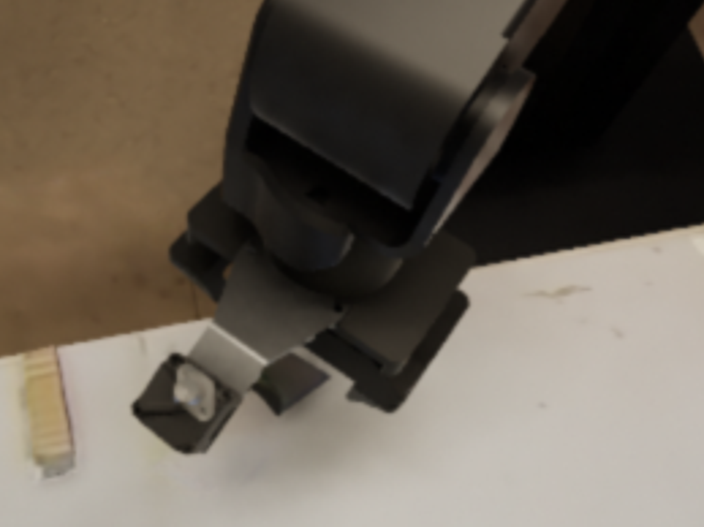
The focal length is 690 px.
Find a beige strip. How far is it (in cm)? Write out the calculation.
Pixel: (44, 392)
Endpoints: (37, 351), (57, 475)
Size in the image = √((57 − 37)² + (475 − 351)²) = 126 px
Physical size ≈ 7.6 cm
Distance = focal length × physical size ÷ size in the image = 690 × 7.6 ÷ 126 = 41.6 cm
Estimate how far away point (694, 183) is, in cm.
102.8
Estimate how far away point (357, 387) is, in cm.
27.7
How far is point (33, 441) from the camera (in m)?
0.401
